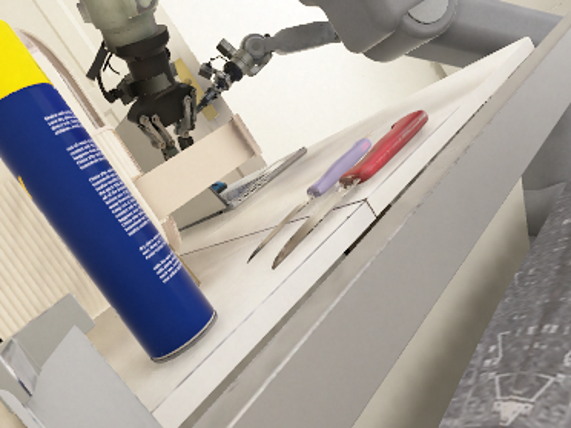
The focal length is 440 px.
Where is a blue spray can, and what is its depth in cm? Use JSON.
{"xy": [89, 230], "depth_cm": 28.3}
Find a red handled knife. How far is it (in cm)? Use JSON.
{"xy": [361, 172], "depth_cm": 40.9}
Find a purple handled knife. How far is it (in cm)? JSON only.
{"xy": [335, 174], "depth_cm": 48.2}
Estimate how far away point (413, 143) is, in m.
0.443
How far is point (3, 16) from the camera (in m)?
1.440
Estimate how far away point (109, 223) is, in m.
0.285
